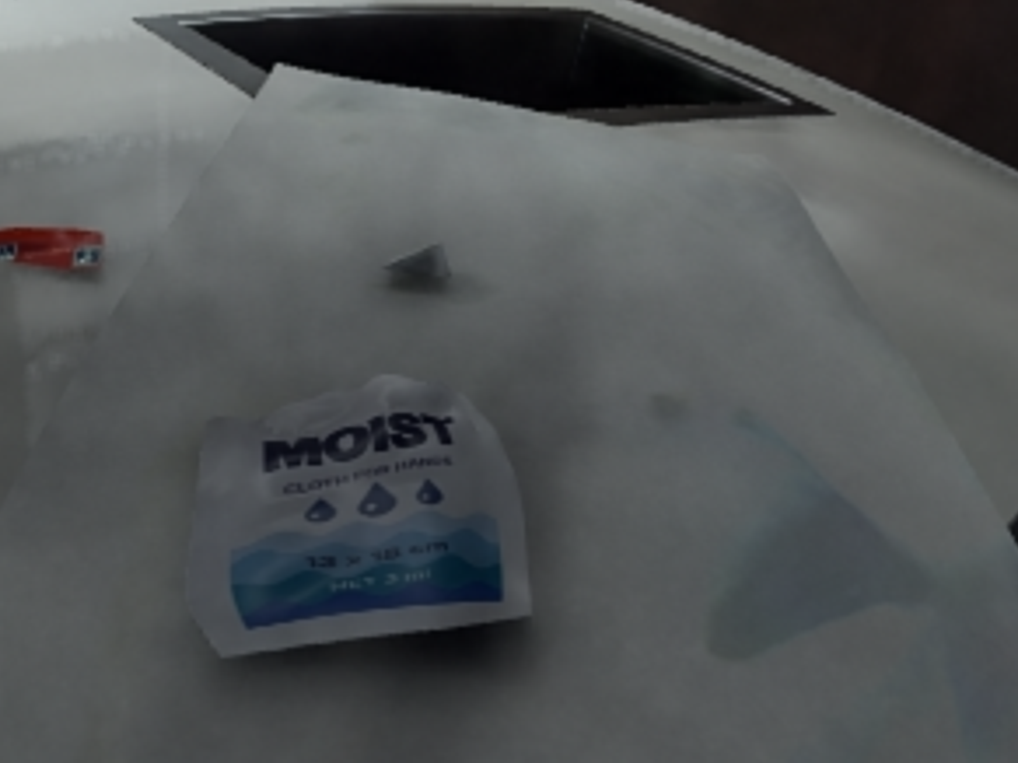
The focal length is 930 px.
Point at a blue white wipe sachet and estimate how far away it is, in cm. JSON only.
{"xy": [309, 526], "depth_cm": 12.4}
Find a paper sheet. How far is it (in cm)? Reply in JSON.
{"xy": [694, 358], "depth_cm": 19.8}
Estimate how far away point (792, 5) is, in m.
0.53
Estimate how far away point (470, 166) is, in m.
0.26
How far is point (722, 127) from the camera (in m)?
0.37
